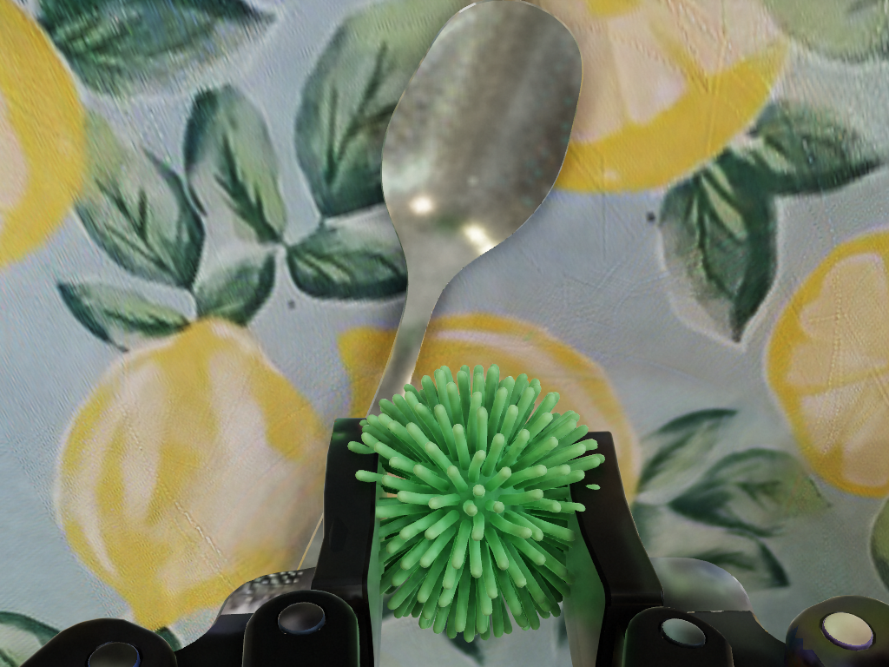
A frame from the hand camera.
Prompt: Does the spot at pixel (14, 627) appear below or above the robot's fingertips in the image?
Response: Below

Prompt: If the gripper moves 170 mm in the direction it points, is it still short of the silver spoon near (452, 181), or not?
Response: No

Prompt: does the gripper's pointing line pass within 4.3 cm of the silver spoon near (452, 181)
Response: Yes

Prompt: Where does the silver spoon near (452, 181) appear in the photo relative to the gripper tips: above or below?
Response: Above

